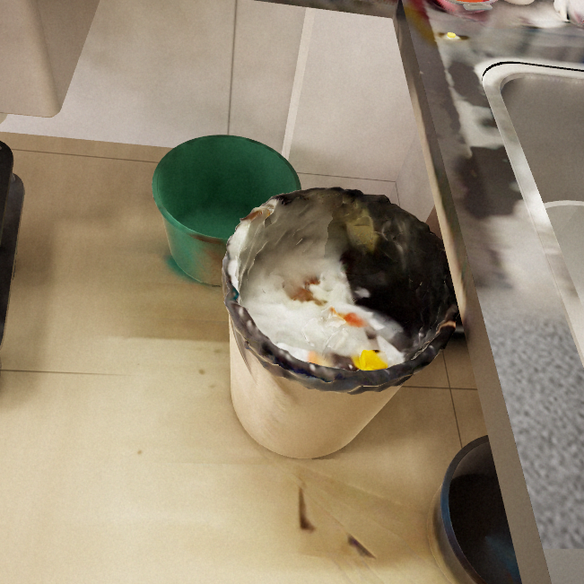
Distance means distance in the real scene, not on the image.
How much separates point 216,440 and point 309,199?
0.613 metres

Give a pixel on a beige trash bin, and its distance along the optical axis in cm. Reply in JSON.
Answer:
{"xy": [357, 274], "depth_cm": 119.2}

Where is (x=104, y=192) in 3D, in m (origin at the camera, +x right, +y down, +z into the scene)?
(-0.571, -0.303, 1.668)

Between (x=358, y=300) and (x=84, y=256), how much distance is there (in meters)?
0.818

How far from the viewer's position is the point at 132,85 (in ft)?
5.306

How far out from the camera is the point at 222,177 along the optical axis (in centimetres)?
162.4

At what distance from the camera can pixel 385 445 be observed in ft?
4.429

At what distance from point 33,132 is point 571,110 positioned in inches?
62.41

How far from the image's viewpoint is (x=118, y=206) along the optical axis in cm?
164.5

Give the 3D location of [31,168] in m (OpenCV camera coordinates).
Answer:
(-0.798, -0.380, 1.680)

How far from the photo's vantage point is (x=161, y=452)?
126.3 cm

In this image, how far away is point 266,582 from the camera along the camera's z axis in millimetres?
1148

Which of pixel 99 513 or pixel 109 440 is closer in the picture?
pixel 99 513

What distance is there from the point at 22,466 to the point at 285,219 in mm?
786

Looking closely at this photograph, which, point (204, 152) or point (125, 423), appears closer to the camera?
point (125, 423)

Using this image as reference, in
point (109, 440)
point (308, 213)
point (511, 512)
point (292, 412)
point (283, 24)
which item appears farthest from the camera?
point (283, 24)

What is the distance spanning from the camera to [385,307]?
115.1cm

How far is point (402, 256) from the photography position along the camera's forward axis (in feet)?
3.695
